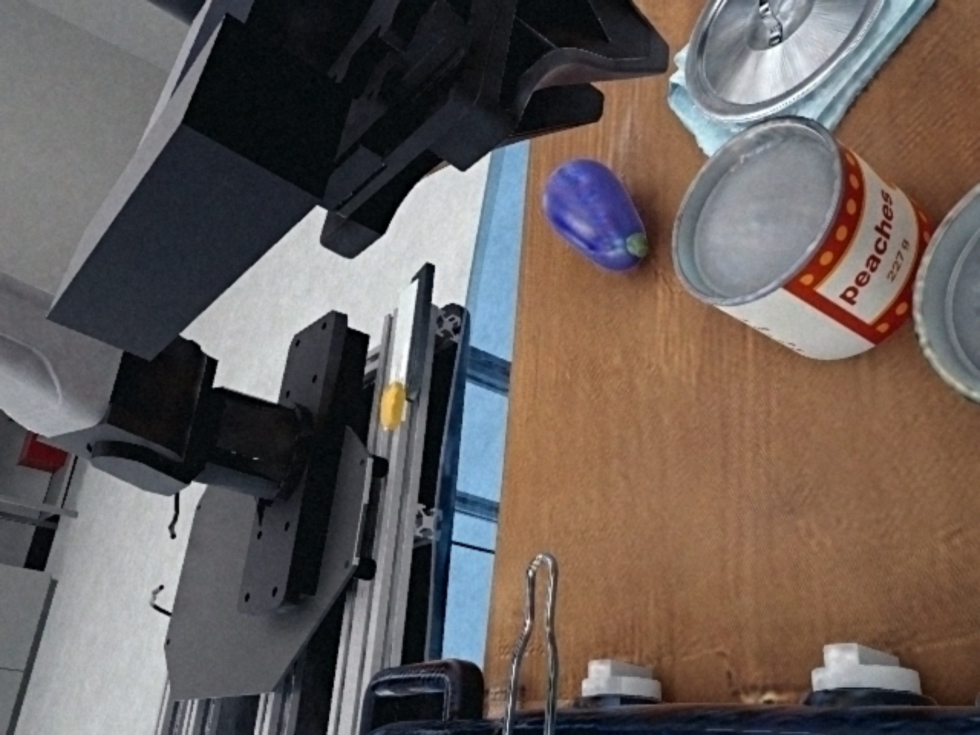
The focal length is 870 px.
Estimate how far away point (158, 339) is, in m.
0.202
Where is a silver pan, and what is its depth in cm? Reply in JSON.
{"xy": [552, 697], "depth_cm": 25.3}
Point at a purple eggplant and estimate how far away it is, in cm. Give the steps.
Location: (607, 231)
Endpoints: (563, 238), (629, 195)
Span in pixels = √((629 − 563)² + (238 − 195)²) = 79 px
Actual span ≈ 3.6 cm
Depth = focal length × actual span ÷ span in pixels = 870 × 3.6 ÷ 79 = 39.6 cm
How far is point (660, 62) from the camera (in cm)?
28.1
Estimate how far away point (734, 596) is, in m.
0.310
